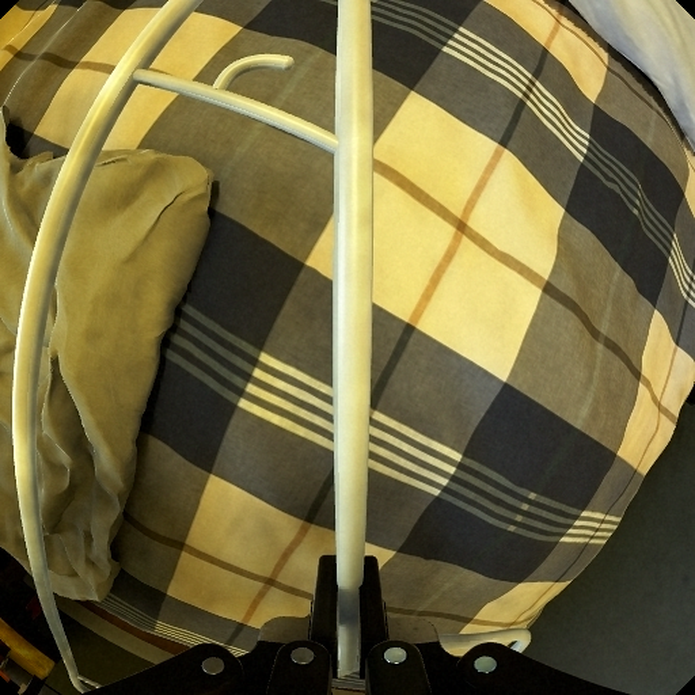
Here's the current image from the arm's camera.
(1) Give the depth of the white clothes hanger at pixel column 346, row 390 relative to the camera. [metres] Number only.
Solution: 0.061
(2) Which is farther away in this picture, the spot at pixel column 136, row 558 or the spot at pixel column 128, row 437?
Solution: spot at pixel column 136, row 558
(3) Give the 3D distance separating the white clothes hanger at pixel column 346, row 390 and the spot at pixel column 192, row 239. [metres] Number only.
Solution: 0.170
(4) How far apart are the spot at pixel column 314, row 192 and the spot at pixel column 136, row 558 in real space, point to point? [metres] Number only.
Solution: 0.325
